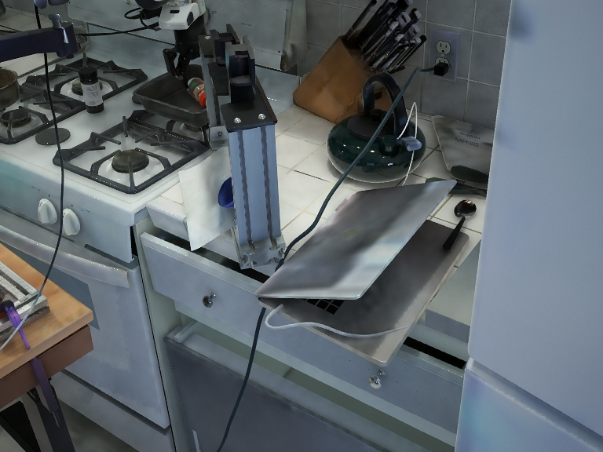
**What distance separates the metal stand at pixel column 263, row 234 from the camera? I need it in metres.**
Around 1.3 m.

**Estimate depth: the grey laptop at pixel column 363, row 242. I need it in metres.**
Around 1.2 m.

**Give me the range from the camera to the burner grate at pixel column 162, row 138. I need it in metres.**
Around 1.7 m.

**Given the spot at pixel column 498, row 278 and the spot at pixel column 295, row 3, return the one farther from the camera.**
The spot at pixel column 295, row 3.

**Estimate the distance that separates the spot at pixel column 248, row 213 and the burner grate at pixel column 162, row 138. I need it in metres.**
Around 0.5 m.

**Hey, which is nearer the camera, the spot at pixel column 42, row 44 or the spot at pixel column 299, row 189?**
The spot at pixel column 42, row 44.

